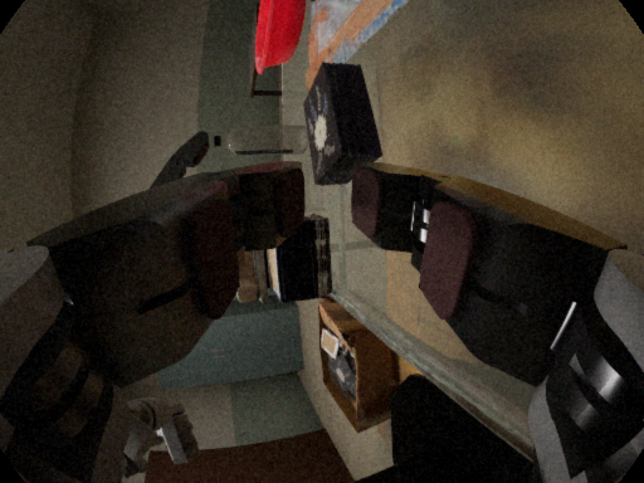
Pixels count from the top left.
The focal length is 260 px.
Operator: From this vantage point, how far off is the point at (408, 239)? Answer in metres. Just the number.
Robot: 0.107
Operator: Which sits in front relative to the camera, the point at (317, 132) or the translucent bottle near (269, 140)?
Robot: point at (317, 132)
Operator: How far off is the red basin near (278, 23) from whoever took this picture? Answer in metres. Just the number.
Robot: 0.553
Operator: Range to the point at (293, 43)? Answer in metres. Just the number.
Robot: 0.645
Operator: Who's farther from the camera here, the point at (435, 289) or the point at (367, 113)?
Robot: point at (367, 113)
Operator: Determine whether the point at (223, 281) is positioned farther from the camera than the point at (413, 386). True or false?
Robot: False
